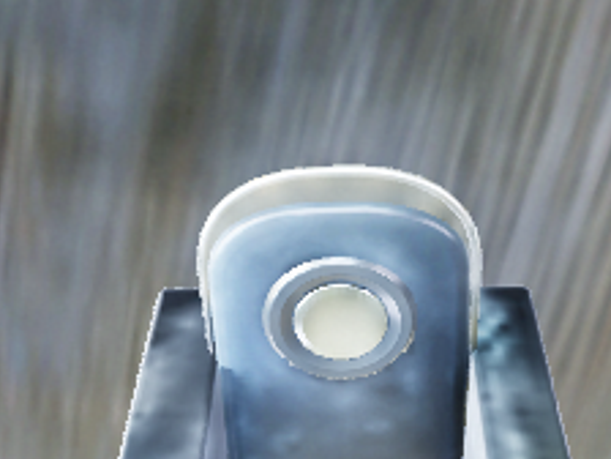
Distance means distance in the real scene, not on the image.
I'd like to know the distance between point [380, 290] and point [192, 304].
2.3 cm.
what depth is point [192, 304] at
10.6 cm.
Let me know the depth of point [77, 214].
17.2 cm.
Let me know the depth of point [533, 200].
16.6 cm.
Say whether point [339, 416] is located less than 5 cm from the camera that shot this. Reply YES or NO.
NO.
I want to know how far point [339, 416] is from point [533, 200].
7.8 cm.
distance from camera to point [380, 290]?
9.2 cm.
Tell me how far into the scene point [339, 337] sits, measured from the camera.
9.4 cm.
